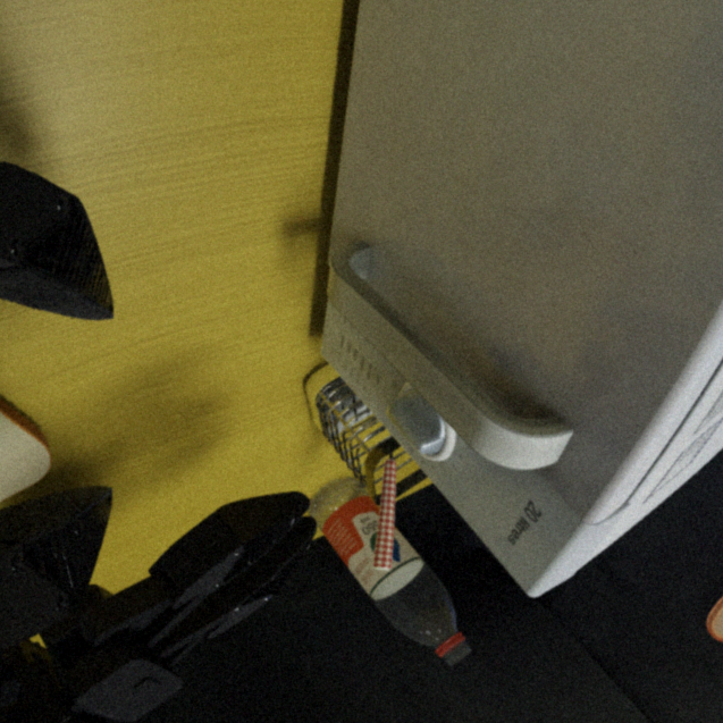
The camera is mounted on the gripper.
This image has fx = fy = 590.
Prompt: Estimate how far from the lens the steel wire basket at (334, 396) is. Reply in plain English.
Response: It's 19.7 inches away.

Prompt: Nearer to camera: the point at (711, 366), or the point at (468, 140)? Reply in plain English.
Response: The nearer one is the point at (711, 366).

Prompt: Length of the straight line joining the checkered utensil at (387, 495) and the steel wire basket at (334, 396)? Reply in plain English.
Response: Looks like 3.9 inches.

